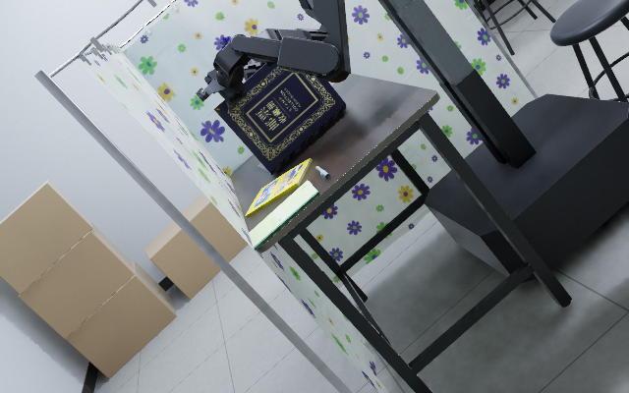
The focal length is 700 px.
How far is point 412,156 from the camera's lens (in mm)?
2817

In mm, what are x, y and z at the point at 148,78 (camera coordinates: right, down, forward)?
(-610, -437, 2584)

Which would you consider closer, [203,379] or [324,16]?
[324,16]

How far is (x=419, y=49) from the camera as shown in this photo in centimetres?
221.7

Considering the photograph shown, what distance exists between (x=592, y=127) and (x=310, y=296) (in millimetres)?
1006

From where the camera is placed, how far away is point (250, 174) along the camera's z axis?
2.463 metres

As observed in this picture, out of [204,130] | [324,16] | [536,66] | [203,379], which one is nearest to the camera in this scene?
[324,16]

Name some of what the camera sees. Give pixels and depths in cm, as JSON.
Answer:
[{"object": "curtain", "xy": [347, 337], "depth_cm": 219.8}, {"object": "pale green notebook", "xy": [295, 207], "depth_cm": 176.6}, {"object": "yellow paperback book", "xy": [288, 179], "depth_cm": 200.5}]

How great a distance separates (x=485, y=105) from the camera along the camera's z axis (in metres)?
2.196

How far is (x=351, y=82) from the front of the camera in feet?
8.249

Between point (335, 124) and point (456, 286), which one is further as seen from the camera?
point (456, 286)

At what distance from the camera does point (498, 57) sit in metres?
2.821

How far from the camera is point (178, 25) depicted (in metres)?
2.557

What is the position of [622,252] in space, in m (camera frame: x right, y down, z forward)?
(0.880, 0.159, 2.003)

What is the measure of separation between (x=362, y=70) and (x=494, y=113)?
68.6 centimetres

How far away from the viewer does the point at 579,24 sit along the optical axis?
2.259m

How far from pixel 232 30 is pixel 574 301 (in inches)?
59.40

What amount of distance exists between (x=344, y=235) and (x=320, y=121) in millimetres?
778
